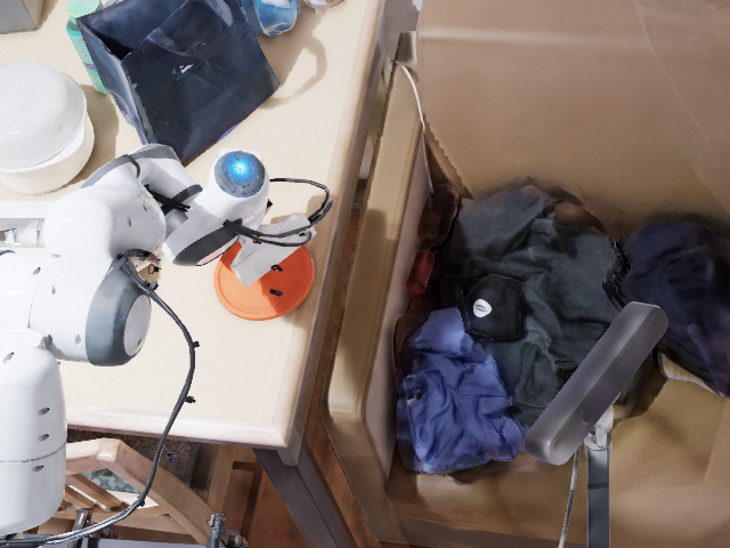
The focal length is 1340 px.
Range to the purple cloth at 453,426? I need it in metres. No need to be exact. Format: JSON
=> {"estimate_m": 2.2}
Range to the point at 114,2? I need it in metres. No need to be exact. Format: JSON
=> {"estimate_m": 2.1}
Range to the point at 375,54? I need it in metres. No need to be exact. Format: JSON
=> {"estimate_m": 2.4}
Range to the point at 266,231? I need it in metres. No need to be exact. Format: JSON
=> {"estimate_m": 2.0}
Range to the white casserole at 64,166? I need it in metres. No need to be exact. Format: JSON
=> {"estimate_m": 2.2}
